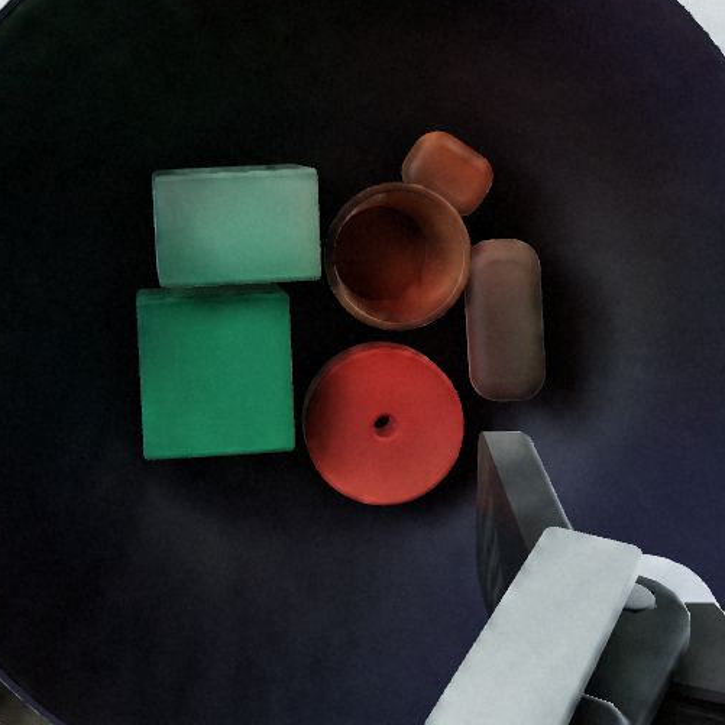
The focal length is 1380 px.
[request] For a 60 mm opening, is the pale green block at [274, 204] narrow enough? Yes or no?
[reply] yes
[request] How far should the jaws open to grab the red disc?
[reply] 36 mm
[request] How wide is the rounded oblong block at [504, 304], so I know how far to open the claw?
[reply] 16 mm
